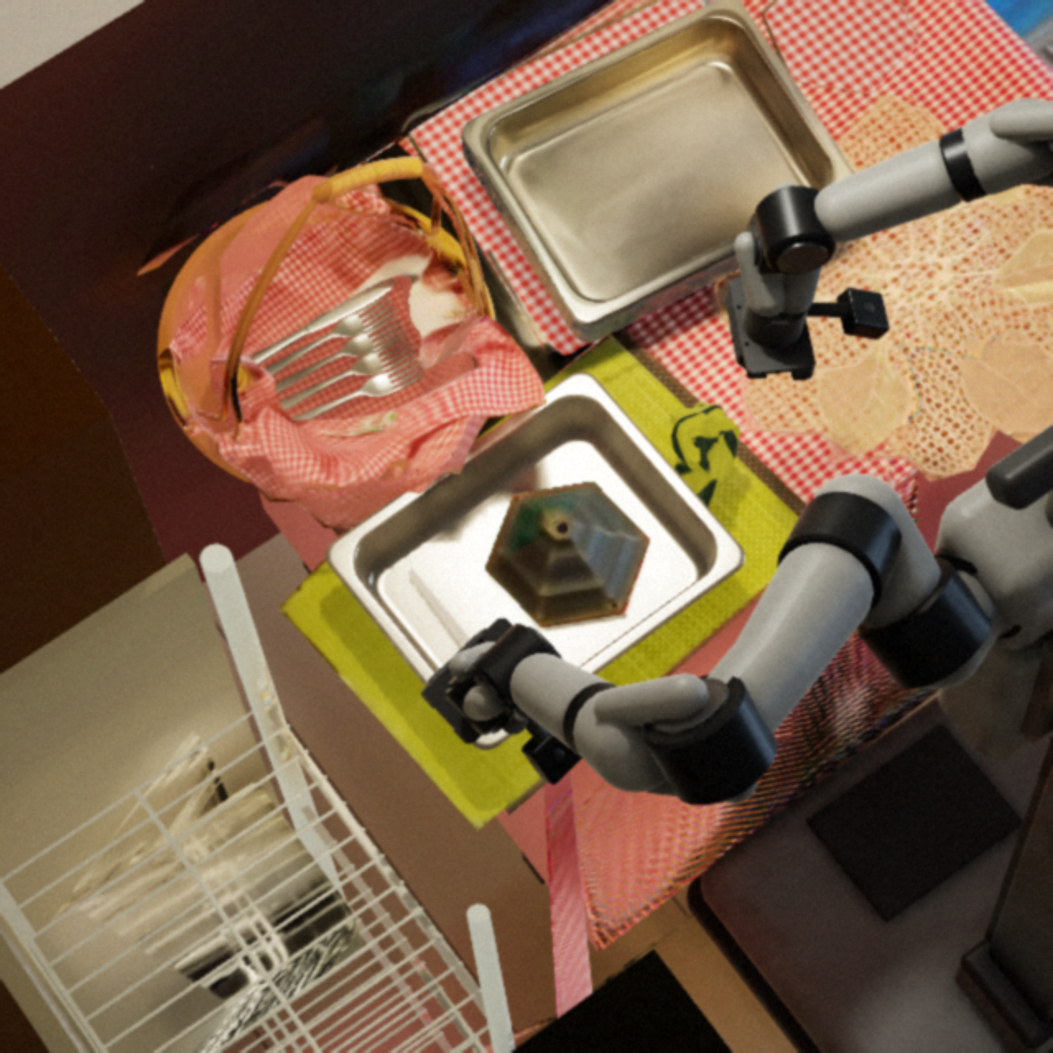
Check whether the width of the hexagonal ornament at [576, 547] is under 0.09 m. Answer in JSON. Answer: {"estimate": false}
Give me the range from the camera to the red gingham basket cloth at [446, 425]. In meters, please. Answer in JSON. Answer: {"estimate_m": 3.04}
